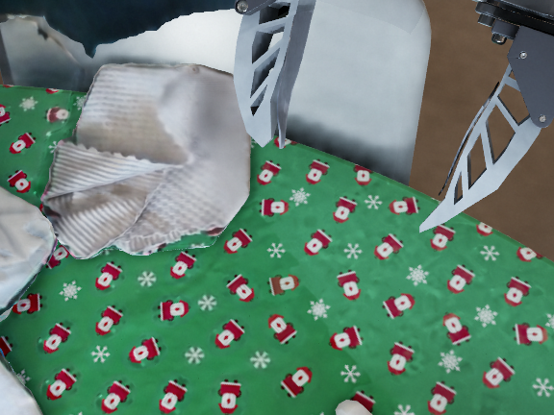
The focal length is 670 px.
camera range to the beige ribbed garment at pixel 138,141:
53 cm
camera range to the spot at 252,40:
29 cm
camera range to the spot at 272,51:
29 cm
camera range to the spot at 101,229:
50 cm
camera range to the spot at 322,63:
50 cm
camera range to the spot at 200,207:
50 cm
